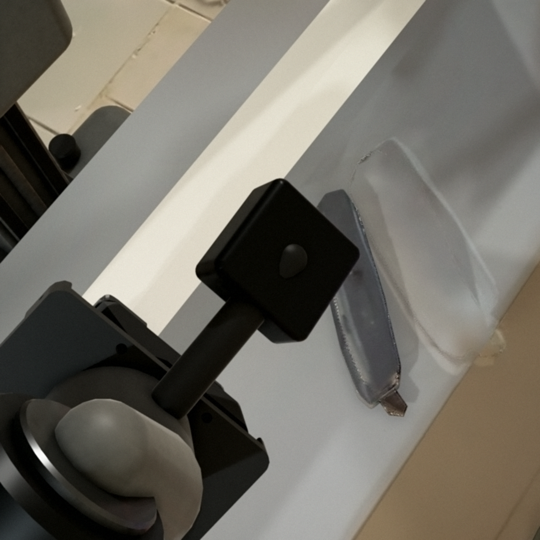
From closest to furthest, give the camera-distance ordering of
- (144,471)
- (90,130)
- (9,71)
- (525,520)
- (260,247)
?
(144,471), (260,247), (525,520), (9,71), (90,130)

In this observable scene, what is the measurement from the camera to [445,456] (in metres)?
0.508

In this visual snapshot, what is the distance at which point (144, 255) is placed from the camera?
461mm

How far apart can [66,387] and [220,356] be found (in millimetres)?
53

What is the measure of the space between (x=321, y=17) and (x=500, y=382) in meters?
0.253

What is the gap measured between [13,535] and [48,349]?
0.125 m

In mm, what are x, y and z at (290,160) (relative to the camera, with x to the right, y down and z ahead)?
(10, -52, 423)

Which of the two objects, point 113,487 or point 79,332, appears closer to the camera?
point 113,487

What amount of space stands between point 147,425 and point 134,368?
0.318 ft

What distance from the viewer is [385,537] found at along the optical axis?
495 mm

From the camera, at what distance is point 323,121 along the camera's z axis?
16.93 inches

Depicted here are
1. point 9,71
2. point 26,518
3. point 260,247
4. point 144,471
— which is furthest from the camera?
point 9,71

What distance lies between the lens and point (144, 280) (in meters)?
0.416

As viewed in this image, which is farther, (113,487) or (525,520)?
(525,520)

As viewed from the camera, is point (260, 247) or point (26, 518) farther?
point (260, 247)

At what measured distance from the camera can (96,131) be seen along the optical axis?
1282 mm

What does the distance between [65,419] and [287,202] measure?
12.1 cm

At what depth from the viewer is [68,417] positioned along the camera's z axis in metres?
0.204

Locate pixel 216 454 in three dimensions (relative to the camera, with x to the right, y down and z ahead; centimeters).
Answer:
(-1.9, 6.7, 32.0)

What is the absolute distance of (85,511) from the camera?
19.0 centimetres

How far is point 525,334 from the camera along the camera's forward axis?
0.532m

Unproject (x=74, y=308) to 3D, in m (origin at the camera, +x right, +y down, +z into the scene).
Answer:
(-0.066, 0.013, 0.299)

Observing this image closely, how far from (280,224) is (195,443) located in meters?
0.086
